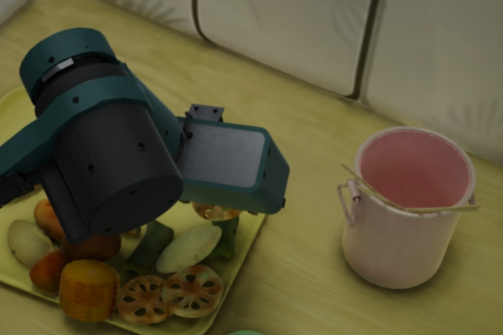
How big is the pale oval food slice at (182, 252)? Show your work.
True size ≈ 6.8 cm
Edges: (156, 269), (221, 229)
Apparent size = √((221 − 156)² + (269 − 229)²) = 76 px
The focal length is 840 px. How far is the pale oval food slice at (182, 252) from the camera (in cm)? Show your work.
Distance from the camera = focal length × true size / apparent size = 840 × 6.8 / 76 = 75.2 cm
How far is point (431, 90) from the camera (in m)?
0.81
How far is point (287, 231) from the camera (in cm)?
77.1
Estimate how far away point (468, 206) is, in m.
0.55
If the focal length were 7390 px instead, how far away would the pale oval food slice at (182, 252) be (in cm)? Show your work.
Distance from the camera = focal length × true size / apparent size = 7390 × 6.8 / 76 = 661.2 cm
